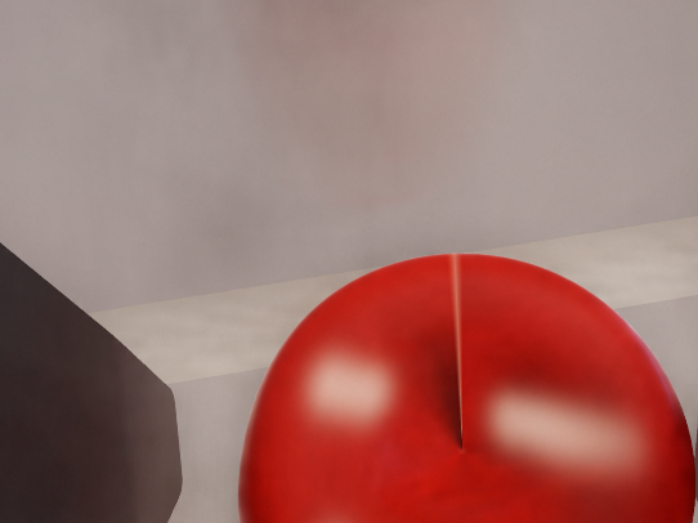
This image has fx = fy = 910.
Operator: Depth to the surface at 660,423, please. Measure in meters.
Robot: It's roughly 0.085m from the lens.
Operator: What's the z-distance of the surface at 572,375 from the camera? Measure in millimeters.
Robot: I'd estimate 89mm.
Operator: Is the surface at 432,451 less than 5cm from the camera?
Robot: no
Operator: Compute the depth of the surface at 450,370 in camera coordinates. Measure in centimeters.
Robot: Close to 9.3cm.
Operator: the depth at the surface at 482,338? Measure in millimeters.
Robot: Around 93mm.
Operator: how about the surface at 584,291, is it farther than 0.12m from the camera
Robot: no
